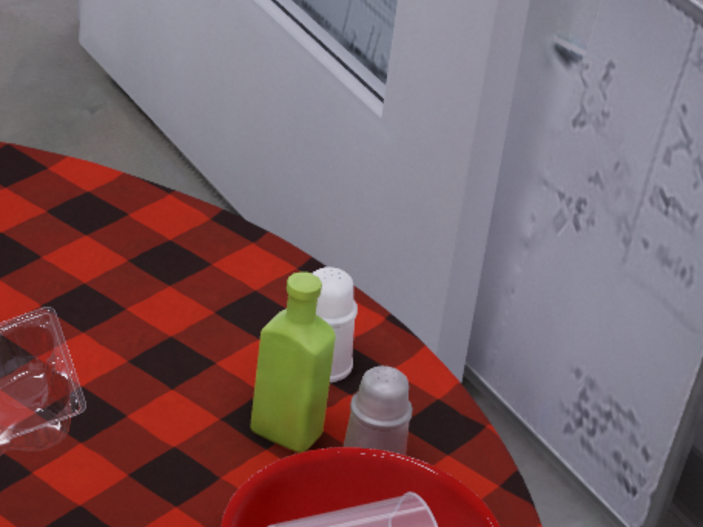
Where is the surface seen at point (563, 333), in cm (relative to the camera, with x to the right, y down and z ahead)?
(24.0, 8.0, 247.9)

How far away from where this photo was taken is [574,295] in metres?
2.454

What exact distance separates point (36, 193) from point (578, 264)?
3.224 ft

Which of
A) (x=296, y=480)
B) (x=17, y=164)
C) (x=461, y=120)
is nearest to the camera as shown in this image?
(x=296, y=480)

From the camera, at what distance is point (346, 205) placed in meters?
2.621

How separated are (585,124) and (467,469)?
106.4 cm

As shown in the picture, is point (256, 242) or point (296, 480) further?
point (256, 242)

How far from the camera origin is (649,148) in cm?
231.6

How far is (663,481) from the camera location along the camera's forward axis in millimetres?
2364

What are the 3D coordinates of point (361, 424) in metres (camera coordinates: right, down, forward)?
(0.006, 0.099, 1.345)

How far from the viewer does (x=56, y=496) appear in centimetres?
132.7

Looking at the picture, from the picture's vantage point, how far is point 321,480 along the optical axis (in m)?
1.303

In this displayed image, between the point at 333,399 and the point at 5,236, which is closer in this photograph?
the point at 333,399

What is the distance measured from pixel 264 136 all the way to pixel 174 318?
128.8 cm

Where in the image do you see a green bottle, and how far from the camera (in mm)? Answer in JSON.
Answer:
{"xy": [276, 413], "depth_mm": 1374}

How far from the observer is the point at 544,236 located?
248.3 centimetres

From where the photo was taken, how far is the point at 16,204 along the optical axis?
1.571 m

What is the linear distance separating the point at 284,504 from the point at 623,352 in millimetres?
1154
